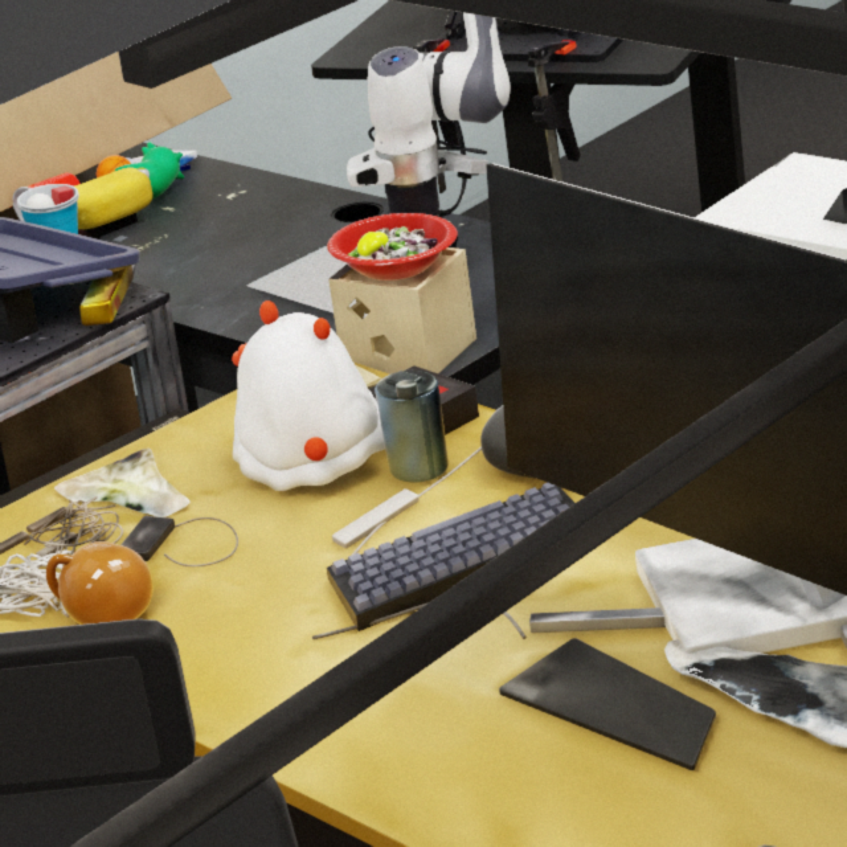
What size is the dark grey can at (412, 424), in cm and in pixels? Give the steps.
Actual span ≈ 14.0 cm
Opposite edges: (403, 370), (422, 481)
Span in the image = sqrt((422 - 403)^2 + (481 - 370)^2) = 113 px
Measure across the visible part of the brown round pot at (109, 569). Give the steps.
Actual span ≈ 12.0 cm
Opposite edges: (49, 587), (150, 577)
Span in the image = sqrt((150 - 49)^2 + (587 - 577)^2) = 101 px
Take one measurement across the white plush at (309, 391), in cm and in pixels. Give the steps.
Actual span ≈ 21.4 cm
Opposite edges: (309, 313), (309, 485)
Span in the image = 485 - 313 = 172 px
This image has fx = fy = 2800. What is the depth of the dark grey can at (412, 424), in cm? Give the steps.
Depth = focal length * actual span / span in the image = 2800 * 14.0 / 113 = 346.9 cm
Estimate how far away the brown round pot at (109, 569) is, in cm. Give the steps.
Depth = focal length * actual span / span in the image = 2800 * 12.0 / 101 = 332.7 cm
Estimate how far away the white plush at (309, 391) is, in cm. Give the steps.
Depth = focal length * actual span / span in the image = 2800 * 21.4 / 172 = 348.4 cm
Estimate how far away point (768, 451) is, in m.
2.927
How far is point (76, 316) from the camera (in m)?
3.941
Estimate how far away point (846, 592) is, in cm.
290.8
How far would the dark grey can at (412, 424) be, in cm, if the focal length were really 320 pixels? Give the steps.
Depth = focal length * actual span / span in the image = 320 * 14.0 / 113 = 39.6 cm
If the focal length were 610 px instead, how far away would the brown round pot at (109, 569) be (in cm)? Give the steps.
Depth = focal length * actual span / span in the image = 610 * 12.0 / 101 = 72.5 cm
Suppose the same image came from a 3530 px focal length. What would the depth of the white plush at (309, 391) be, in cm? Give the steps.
Depth = focal length * actual span / span in the image = 3530 * 21.4 / 172 = 439.2 cm
